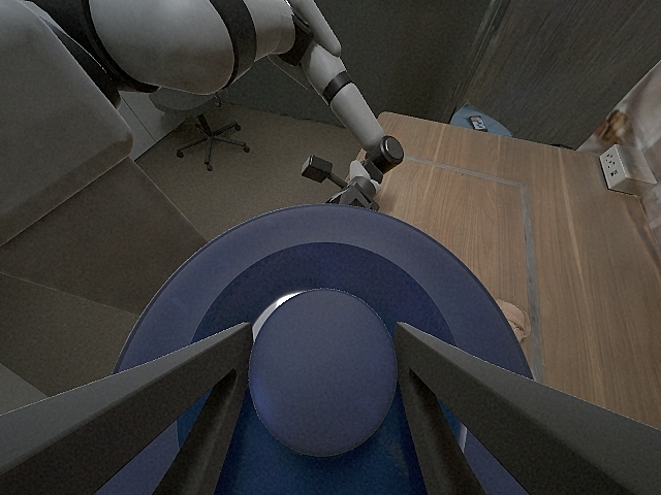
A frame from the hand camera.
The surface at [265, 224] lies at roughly 111 mm from the camera.
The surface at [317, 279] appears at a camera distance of 97 mm.
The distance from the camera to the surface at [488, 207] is 566 mm.
